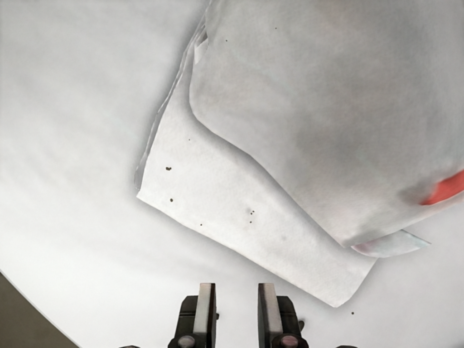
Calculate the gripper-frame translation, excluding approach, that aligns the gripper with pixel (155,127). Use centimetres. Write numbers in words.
Left: four centimetres and up: six centimetres.
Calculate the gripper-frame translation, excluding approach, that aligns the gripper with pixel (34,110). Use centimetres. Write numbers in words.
Left: eleven centimetres and up: seven centimetres.
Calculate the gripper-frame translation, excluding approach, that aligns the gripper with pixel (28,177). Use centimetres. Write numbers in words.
Left: twelve centimetres and up: three centimetres.
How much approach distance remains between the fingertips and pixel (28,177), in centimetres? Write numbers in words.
Eight centimetres.
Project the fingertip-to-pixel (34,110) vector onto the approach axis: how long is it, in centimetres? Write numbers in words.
Nine centimetres.
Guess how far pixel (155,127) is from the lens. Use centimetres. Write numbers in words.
Twenty-four centimetres.
